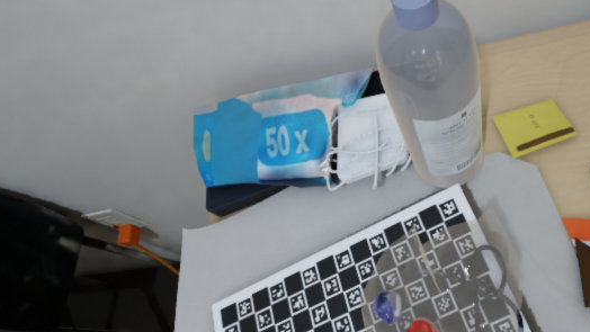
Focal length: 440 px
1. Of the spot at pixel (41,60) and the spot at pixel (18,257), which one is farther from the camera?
spot at pixel (18,257)
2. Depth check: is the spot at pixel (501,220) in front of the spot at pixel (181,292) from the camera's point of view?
yes
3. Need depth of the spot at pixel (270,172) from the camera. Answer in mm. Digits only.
525
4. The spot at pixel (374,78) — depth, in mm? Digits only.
543
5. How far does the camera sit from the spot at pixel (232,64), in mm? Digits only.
586
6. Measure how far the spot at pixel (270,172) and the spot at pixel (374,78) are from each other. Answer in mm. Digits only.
170
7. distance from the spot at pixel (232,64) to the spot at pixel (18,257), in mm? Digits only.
535
